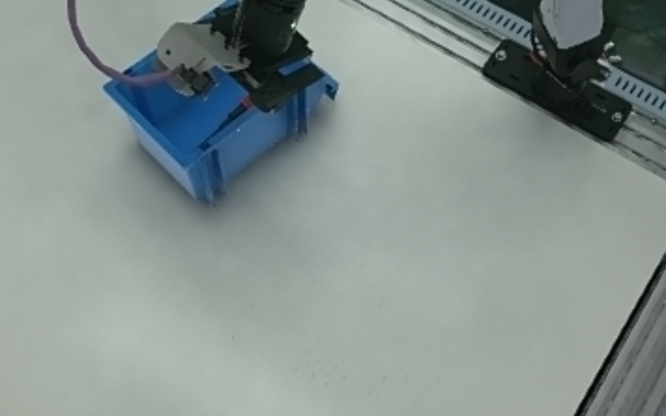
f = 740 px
The depth of pixel column 27, row 375 is 32.1 inches.
In the real scene, pixel column 174, row 141 and pixel column 369, row 197 are separated by 10.3 inches, point to point.
Measured in 3D, the distance from pixel column 406, row 274 to pixel column 182, row 29 is 15.3 inches.
In the real scene, pixel column 382, row 104 and pixel column 27, row 375 are separated by 21.8 inches, point to point.
